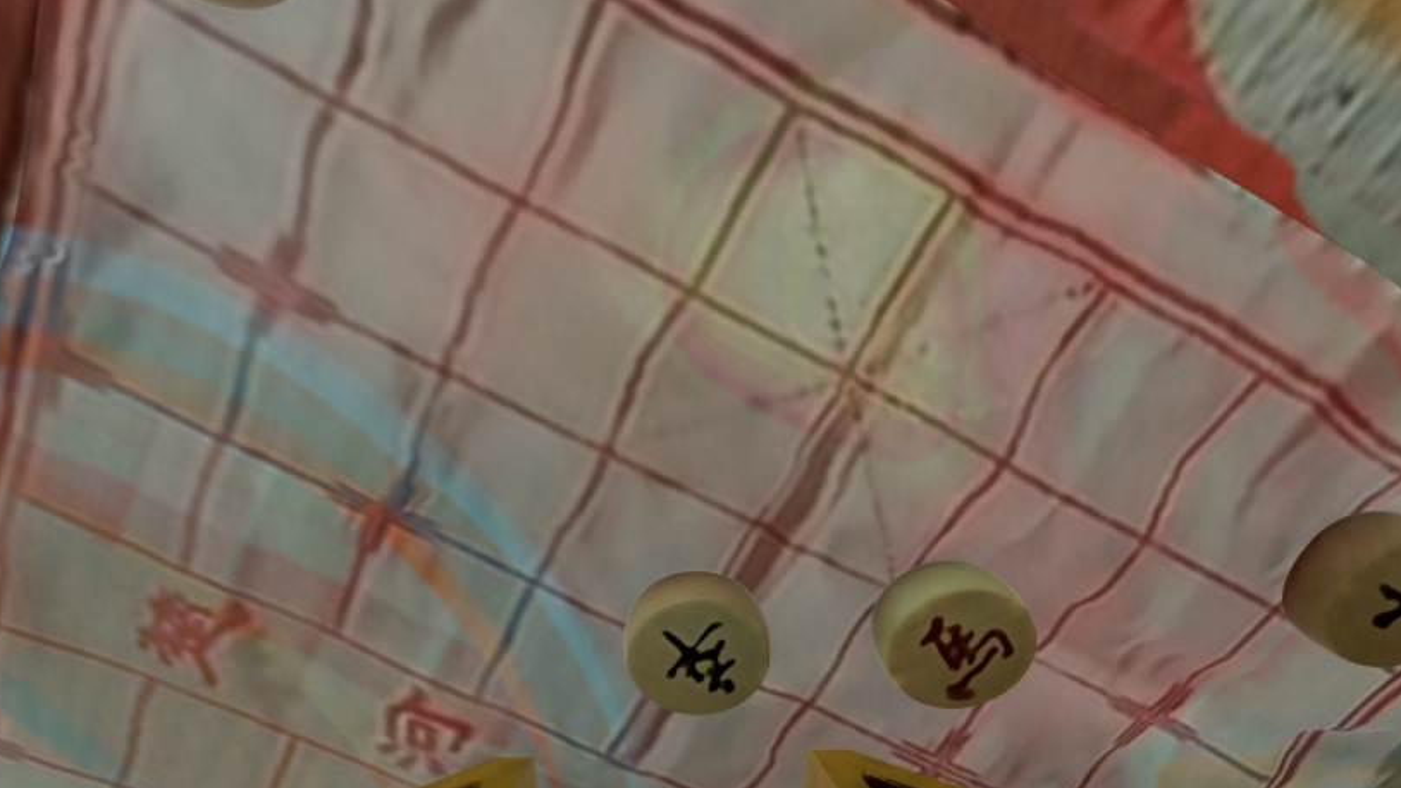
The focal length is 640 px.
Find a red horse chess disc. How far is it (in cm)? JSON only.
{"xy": [969, 621], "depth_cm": 10.9}
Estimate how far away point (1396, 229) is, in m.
0.097
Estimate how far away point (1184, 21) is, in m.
0.089
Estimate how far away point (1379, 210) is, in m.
0.096
